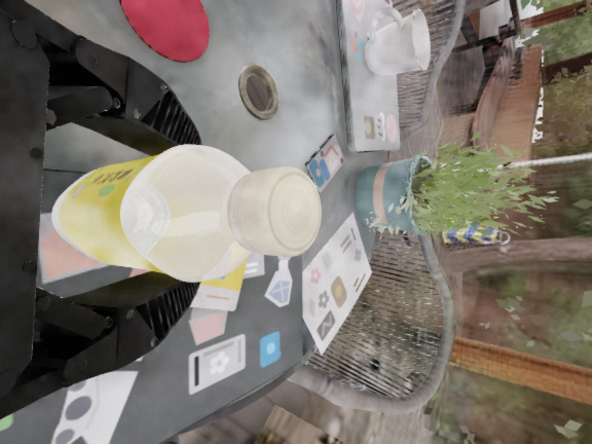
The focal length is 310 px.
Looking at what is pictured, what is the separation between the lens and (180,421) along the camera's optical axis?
0.293 metres

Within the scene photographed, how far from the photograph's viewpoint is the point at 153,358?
0.275 m

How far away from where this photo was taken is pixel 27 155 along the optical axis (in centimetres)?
6.9

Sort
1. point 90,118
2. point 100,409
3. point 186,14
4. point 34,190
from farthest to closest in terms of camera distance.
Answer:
point 186,14, point 100,409, point 90,118, point 34,190

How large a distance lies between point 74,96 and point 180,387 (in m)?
0.278

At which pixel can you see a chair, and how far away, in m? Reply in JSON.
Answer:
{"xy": [400, 404], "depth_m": 0.752}

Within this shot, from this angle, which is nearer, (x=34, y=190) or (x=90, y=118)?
(x=34, y=190)

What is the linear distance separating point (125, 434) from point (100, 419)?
2.7cm

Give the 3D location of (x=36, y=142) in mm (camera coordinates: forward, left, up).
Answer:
(71, 55, 17)

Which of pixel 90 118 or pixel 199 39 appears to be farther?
pixel 199 39

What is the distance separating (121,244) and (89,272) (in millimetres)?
130

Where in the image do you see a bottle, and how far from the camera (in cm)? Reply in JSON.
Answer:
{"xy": [189, 198], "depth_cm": 11.4}

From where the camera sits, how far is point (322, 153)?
0.491m

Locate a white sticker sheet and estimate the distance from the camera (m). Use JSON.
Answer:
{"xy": [330, 285], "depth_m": 0.519}

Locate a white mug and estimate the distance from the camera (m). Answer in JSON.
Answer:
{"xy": [393, 50], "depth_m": 0.502}

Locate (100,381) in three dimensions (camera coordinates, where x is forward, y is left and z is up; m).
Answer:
(0.245, 0.146, -0.121)

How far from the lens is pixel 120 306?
4.55 inches

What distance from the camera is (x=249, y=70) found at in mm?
377

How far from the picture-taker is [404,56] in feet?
1.630

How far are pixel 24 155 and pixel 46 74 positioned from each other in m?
0.019

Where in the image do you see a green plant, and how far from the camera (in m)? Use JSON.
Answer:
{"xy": [417, 181], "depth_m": 0.575}

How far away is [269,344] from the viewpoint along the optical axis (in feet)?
1.244
